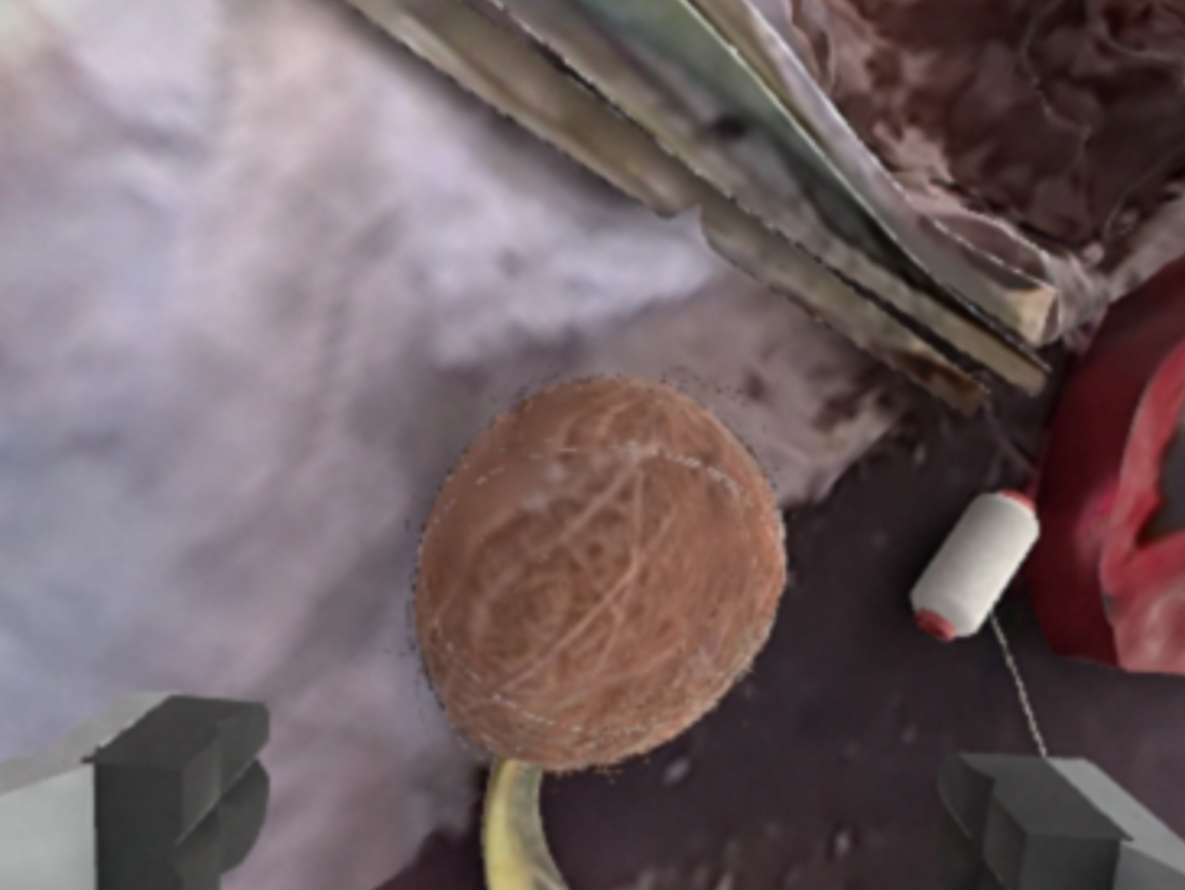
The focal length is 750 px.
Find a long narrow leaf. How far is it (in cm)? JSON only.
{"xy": [540, 108], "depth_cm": 19.4}
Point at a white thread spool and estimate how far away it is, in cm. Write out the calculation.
Pixel: (956, 570)
Edge pixels: (929, 633), (1021, 494)
Span in pixels = √((1021 - 929)² + (633 - 494)²) = 167 px
Real span ≈ 5.6 cm
Depth = focal length × real span / span in pixels = 750 × 5.6 / 167 = 25.1 cm
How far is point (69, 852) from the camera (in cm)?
6.8
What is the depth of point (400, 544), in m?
0.186
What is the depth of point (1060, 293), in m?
0.245
